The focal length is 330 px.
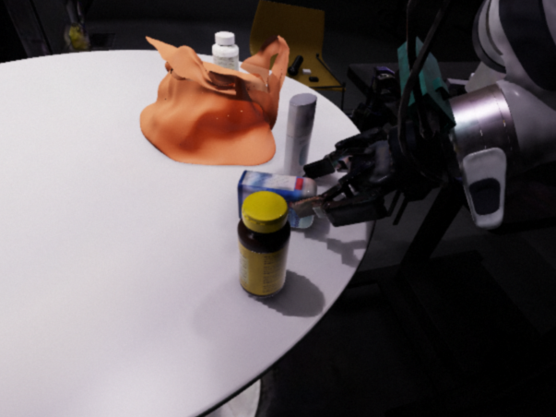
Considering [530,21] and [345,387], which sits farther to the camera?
[345,387]

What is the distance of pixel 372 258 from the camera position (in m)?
1.748

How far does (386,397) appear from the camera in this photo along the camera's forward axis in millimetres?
1267

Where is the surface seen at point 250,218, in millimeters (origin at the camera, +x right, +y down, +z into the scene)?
(-23, 8, 276)

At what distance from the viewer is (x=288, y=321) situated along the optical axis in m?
0.326

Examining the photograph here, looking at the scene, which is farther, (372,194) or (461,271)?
(461,271)

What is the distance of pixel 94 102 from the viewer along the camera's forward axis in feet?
2.092

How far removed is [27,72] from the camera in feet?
2.373

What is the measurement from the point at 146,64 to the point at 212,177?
1.598 feet

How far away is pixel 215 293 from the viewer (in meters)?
0.344

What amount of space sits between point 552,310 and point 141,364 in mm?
1980

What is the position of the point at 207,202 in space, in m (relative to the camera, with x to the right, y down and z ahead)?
(-0.095, -0.008, 0.447)

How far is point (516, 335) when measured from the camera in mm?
1228

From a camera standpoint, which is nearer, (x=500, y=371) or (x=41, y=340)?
(x=41, y=340)

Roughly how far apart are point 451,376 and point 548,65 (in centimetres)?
124.5

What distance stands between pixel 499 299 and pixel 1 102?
5.491ft

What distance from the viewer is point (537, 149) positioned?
0.277 m

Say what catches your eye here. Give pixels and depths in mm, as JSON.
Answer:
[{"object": "orange bag", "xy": [214, 113], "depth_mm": 469}, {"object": "dark bottle", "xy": [268, 278], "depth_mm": 318}]
